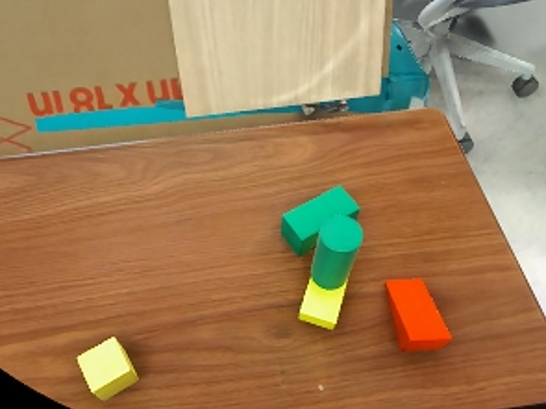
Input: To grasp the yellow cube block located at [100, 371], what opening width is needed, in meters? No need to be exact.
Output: The estimated width of the yellow cube block located at [100, 371] is 0.03 m.
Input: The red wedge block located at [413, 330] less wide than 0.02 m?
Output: No.
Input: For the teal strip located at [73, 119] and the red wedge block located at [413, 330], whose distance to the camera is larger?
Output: Of the two, the teal strip located at [73, 119] and the red wedge block located at [413, 330], the farther is the teal strip.
